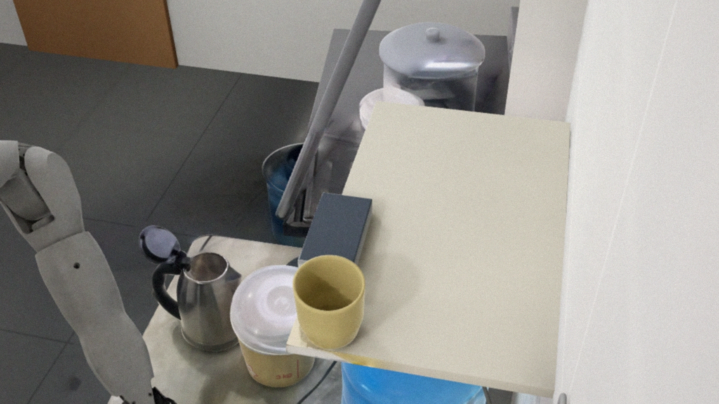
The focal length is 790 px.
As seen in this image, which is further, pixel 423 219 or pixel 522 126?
pixel 522 126

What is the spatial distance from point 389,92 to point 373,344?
4.819 feet

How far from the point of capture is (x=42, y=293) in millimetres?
2930

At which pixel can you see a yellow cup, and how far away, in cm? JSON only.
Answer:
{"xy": [335, 311], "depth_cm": 85.9}

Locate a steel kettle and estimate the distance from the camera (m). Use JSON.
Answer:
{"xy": [199, 285], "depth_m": 1.678}

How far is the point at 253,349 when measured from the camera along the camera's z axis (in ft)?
5.198

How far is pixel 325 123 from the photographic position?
1.864 meters

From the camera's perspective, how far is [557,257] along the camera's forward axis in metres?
1.026

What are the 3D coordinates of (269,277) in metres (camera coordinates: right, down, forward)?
(-0.190, 0.160, 1.677)

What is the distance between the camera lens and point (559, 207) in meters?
1.099

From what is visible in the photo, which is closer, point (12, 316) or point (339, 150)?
point (339, 150)

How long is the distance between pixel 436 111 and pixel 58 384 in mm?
1908

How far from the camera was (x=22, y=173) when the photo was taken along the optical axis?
1298 mm

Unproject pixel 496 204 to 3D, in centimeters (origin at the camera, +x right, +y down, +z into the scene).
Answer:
(19.1, 0.3, 110.6)

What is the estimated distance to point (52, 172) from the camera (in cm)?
132.1

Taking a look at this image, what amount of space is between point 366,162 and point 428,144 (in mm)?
105

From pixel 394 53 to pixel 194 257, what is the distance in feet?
2.828

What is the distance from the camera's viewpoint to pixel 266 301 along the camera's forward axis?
5.348ft

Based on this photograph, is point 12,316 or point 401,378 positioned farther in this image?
point 12,316
